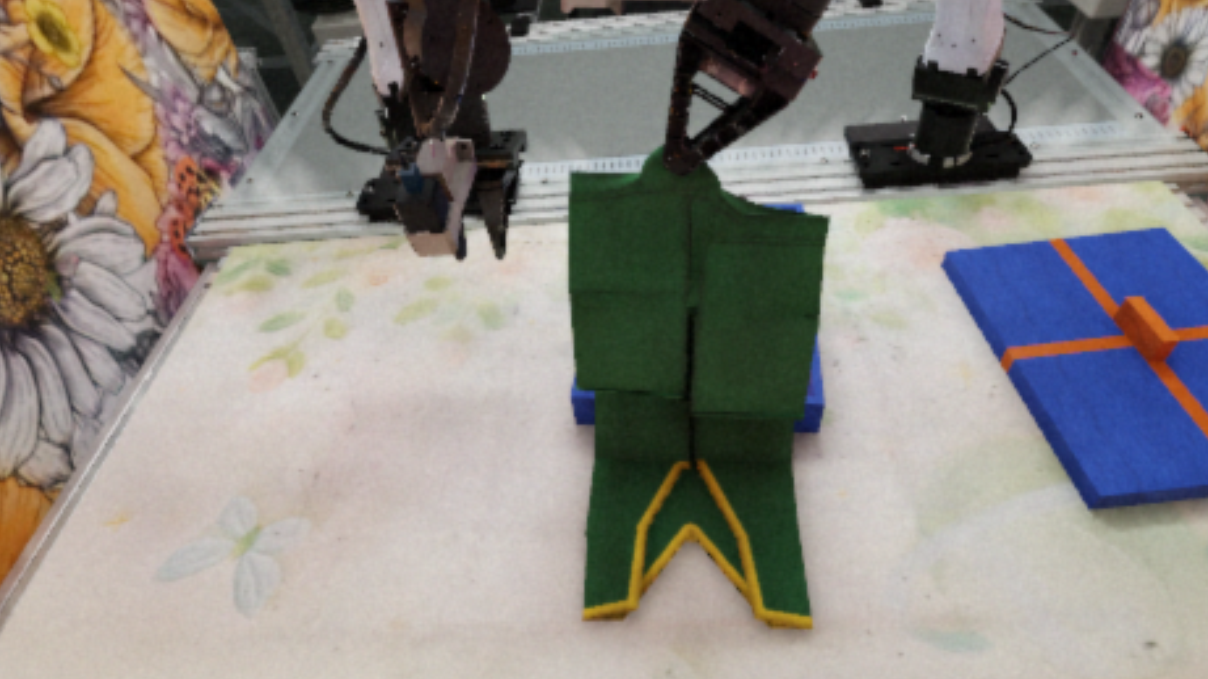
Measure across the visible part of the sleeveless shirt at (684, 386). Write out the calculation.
Actual size ≈ 16.3 cm
Edge pixels: (576, 382), (806, 391)
Apparent size = sqrt((806 - 576)^2 + (391 - 382)^2) = 230 px
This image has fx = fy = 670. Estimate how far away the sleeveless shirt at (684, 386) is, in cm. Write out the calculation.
Distance from the camera = focal length * actual size / apparent size = 670 * 16.3 / 230 = 47.5 cm
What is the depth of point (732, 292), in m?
0.440
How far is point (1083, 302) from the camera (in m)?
0.631
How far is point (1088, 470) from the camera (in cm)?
51.4
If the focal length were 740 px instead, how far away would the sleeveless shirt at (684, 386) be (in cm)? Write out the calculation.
Distance from the camera = focal length * actual size / apparent size = 740 * 16.3 / 230 = 52.4 cm
